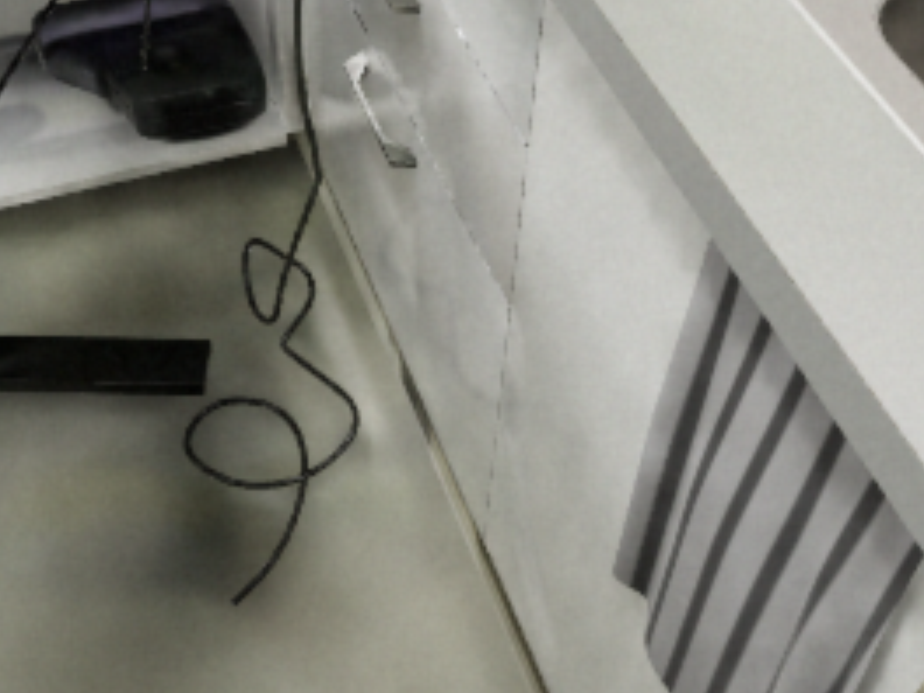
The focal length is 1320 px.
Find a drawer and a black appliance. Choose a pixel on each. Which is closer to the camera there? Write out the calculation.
Drawer: at (362, 169), depth ≈ 153.5 cm
Black appliance: at (204, 92), depth ≈ 176.2 cm
Compare the depths: 153.5 < 176.2
Closer: drawer
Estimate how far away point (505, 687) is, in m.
1.40
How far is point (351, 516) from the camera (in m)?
1.52
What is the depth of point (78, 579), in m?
1.45
